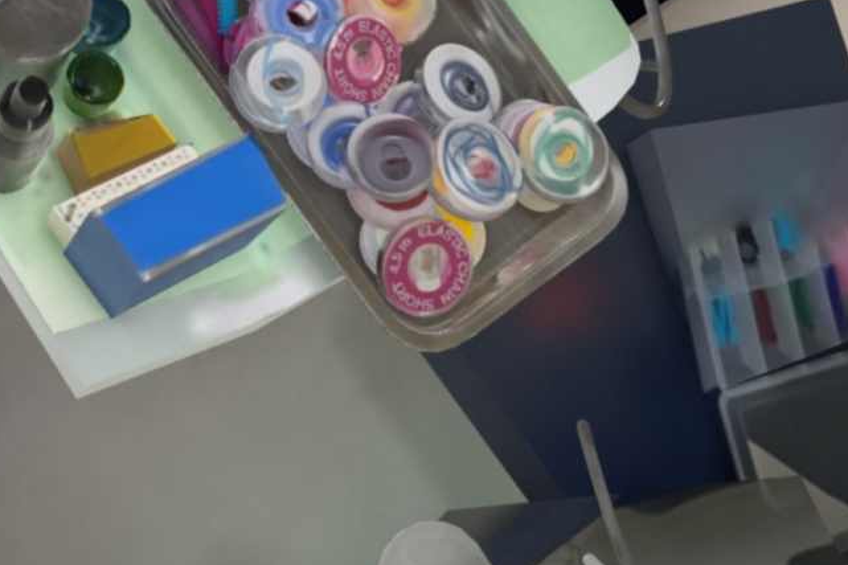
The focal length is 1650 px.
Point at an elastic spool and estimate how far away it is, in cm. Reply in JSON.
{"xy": [429, 275], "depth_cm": 93.1}
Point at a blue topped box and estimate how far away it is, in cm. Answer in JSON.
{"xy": [109, 256], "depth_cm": 82.1}
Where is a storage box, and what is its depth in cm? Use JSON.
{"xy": [802, 241], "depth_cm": 157.0}
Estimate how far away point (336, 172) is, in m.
0.916
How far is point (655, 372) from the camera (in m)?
1.537
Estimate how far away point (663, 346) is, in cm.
154.4
